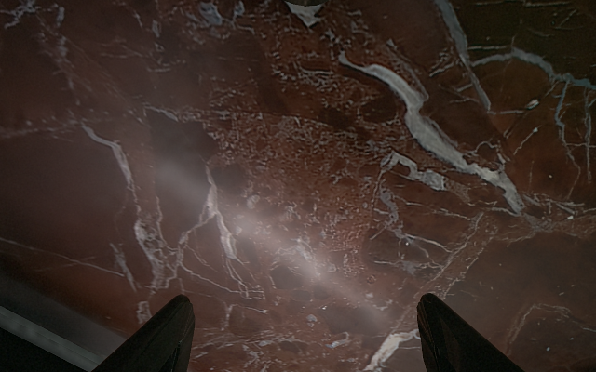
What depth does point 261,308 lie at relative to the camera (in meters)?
0.169

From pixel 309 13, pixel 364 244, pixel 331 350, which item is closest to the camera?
pixel 309 13

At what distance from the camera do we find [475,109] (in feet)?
0.449

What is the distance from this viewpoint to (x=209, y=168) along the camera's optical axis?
5.71 inches

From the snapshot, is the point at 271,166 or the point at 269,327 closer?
the point at 271,166

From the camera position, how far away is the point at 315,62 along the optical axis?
0.429 ft

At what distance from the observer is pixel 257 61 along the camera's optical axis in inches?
5.15

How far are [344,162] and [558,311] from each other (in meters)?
0.163

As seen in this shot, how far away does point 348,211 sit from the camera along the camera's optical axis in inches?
5.98

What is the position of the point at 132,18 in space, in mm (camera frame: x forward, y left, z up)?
(126, 74, 76)

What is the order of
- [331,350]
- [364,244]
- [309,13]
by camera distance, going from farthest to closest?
[331,350] > [364,244] > [309,13]

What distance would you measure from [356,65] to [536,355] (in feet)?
0.703

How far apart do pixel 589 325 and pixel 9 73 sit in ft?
1.144

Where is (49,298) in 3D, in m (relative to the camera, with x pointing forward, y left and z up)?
(0.167, 0.148, -0.068)

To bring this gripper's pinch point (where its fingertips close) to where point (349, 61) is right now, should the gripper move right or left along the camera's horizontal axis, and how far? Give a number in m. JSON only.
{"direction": "right", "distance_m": 0.022}

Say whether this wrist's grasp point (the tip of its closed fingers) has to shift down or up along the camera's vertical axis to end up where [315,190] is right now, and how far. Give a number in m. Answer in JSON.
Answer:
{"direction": "up", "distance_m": 0.042}

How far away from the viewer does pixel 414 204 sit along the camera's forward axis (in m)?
0.151

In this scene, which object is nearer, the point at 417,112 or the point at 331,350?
the point at 417,112

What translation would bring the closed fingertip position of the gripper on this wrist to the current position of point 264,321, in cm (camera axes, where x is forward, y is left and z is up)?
(7.4, 2.3, -3.9)

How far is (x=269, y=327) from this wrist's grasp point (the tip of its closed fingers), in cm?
9.0

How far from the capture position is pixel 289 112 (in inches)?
5.40

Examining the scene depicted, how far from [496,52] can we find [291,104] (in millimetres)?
98

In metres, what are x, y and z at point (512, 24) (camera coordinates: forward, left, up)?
(0.126, -0.097, 0.073)

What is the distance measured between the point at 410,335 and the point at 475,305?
0.141ft

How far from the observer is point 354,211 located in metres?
0.152

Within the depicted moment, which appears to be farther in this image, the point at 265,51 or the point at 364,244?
the point at 364,244

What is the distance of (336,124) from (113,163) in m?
0.116
